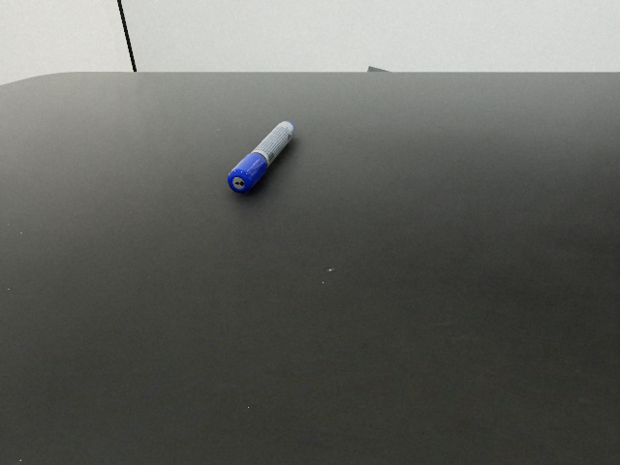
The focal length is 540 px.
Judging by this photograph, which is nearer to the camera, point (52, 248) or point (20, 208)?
point (52, 248)

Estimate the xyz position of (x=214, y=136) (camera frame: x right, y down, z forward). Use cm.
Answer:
(-9.1, -9.2, 51.3)

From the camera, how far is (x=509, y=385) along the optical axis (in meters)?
0.20

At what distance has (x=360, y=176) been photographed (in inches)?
15.40

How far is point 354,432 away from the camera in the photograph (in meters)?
0.19

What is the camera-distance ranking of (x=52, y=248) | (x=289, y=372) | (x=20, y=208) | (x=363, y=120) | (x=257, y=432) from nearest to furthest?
(x=257, y=432) → (x=289, y=372) → (x=52, y=248) → (x=20, y=208) → (x=363, y=120)

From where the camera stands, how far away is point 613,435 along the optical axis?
17.6 cm

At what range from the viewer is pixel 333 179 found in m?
0.39

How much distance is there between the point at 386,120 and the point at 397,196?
17.6cm

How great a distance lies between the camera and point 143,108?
0.64m

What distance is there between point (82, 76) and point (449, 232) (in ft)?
2.51

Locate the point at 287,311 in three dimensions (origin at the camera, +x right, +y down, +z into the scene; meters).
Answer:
(-0.011, 0.037, 0.252)

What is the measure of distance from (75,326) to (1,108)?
1.874 feet

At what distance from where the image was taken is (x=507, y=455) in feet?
0.56

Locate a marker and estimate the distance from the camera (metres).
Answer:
(284, 133), 0.453 metres

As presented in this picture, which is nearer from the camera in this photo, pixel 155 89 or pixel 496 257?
pixel 496 257

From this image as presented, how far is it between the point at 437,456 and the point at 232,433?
7.0 cm

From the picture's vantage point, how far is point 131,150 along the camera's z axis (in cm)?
49.4
